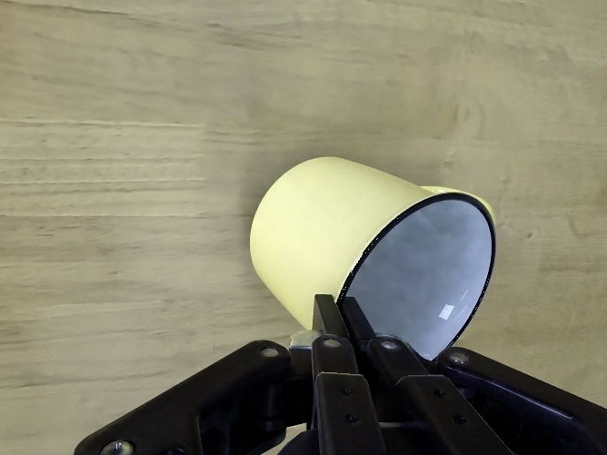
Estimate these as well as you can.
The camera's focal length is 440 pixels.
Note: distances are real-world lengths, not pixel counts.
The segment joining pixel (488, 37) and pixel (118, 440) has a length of 283 millimetres.
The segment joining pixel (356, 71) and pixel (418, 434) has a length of 207 millimetres.
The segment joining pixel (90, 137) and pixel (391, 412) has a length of 197 millimetres.
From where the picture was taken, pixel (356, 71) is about 253 millimetres away.
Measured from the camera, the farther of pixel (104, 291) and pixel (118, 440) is pixel (104, 291).
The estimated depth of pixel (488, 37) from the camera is 270 millimetres.
